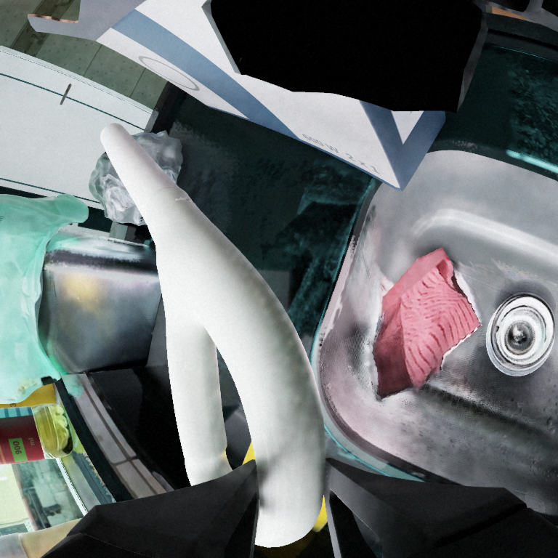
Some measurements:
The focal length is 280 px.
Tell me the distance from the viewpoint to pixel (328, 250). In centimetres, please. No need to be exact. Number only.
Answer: 25
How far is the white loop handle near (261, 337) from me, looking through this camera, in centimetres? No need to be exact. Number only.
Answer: 8
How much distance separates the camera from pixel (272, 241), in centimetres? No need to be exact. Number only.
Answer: 28
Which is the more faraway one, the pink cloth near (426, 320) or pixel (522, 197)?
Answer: pink cloth near (426, 320)
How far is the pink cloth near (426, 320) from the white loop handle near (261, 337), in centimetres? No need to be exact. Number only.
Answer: 29
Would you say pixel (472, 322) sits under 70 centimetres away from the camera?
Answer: Yes.
